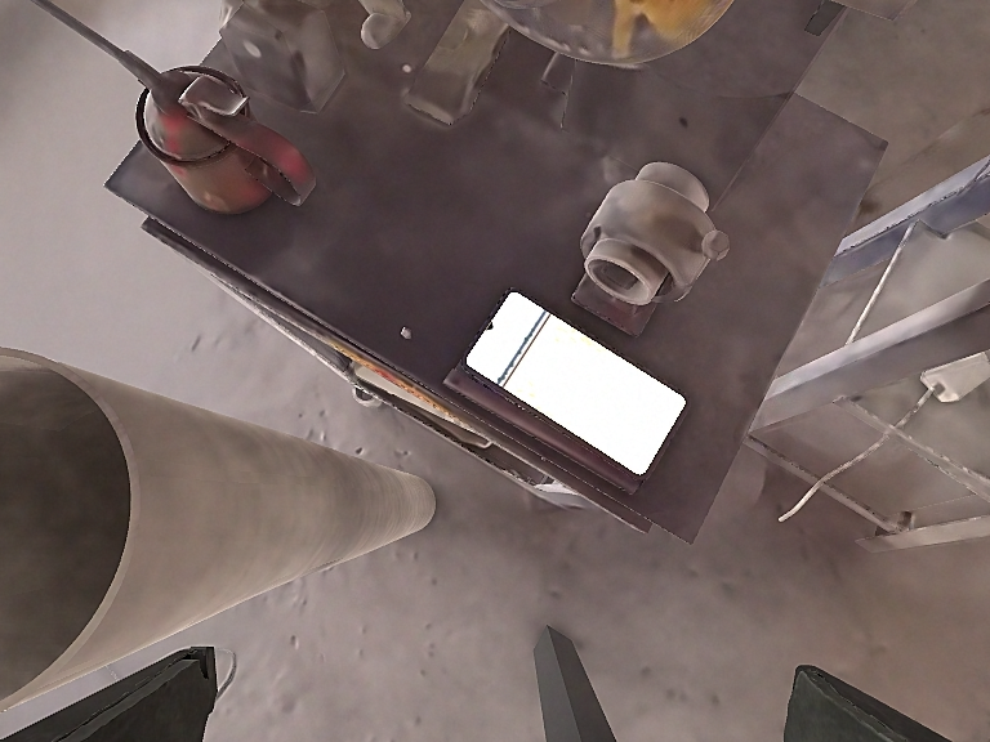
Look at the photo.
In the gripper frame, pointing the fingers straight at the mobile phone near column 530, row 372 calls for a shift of 1.9 centimeters right and 4.3 centimeters down.
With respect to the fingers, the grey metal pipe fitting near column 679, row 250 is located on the right.
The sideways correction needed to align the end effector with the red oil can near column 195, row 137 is 20.3 centimeters left.
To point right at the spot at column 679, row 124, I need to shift 12.2 centimeters right and 13.3 centimeters up.
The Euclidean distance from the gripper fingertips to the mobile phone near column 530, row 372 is 33.9 centimeters.
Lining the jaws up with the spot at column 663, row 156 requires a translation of 12.0 centimeters right and 11.5 centimeters up.
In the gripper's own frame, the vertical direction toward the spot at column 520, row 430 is down.
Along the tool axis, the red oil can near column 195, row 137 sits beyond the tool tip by 32.1 centimeters.
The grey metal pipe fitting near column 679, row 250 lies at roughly 32.7 centimeters from the camera.
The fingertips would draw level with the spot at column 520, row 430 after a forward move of 32.7 centimeters.
